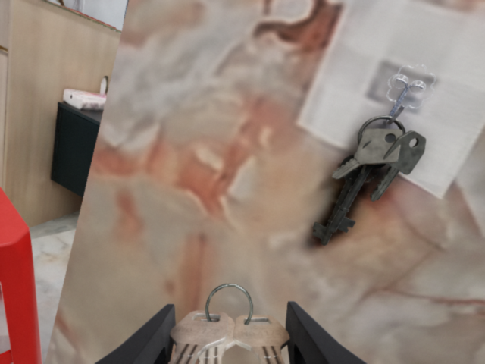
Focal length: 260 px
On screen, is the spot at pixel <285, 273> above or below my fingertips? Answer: Above.
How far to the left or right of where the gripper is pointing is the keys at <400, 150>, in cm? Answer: 9.8cm to the right.
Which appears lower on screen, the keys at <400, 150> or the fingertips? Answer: The fingertips.
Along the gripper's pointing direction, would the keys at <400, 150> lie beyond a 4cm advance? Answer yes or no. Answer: Yes.
